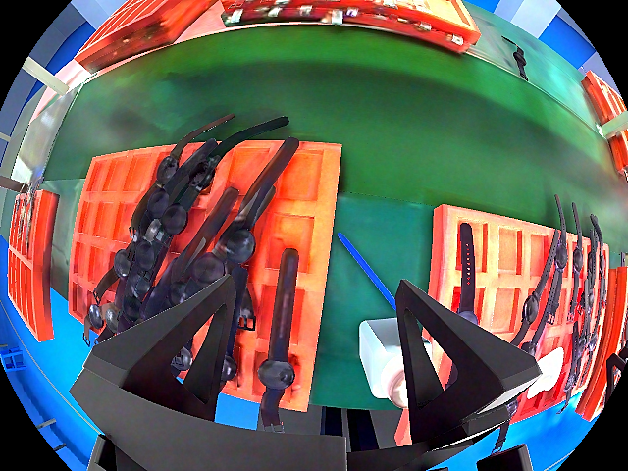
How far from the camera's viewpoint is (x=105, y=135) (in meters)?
0.35

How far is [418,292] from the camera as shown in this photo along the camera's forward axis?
0.298 ft

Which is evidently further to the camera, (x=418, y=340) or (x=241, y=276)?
(x=241, y=276)

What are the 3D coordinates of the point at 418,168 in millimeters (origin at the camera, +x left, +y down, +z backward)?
(-145, -93, -291)

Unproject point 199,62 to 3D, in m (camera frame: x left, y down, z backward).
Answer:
(0.239, -0.362, -0.350)

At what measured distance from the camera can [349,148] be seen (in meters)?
0.30

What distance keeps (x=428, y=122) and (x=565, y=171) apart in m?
0.36

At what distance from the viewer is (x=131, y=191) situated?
0.29m

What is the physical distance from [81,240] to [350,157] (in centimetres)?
51.0

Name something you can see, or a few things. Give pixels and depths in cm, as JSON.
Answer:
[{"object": "black watch", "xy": [272, 377], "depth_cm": 23.4}, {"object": "red tray", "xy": [409, 29], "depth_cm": 30.8}]

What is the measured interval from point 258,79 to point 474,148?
1.226ft

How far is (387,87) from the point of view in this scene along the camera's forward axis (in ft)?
1.02

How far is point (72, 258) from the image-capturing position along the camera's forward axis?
0.29 meters

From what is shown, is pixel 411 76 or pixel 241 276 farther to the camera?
pixel 411 76

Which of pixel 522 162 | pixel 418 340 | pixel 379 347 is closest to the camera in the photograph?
pixel 418 340

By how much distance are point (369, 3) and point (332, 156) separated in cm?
35.4

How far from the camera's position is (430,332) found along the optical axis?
2.94 inches

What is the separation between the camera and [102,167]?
31.8 centimetres
